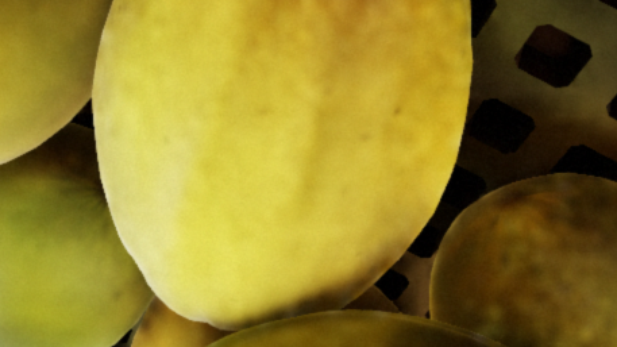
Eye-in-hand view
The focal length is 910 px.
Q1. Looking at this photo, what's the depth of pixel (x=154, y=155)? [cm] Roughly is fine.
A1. ~13 cm

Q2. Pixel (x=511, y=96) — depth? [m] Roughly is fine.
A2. ~0.17 m

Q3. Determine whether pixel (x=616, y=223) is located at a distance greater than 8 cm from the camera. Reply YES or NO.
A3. YES

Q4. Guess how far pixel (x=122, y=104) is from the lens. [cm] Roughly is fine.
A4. ~13 cm

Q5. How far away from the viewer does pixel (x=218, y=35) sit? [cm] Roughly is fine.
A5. ~11 cm

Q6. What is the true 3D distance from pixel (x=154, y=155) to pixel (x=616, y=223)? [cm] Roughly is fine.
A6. ~8 cm

